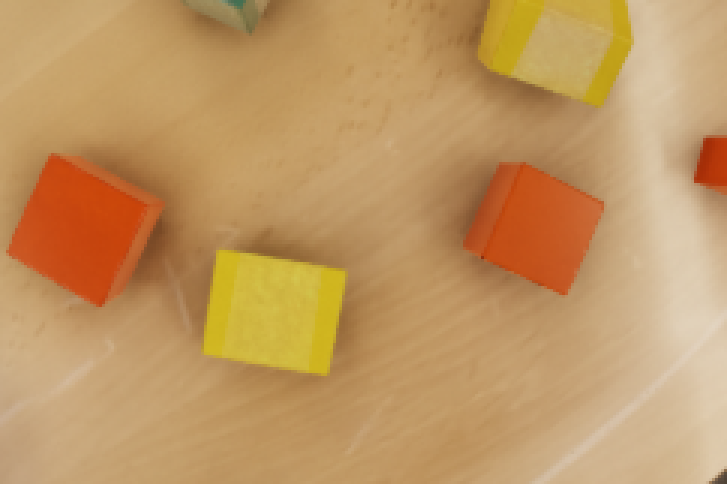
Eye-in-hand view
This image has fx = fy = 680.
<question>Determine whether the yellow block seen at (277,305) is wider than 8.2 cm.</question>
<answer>no</answer>
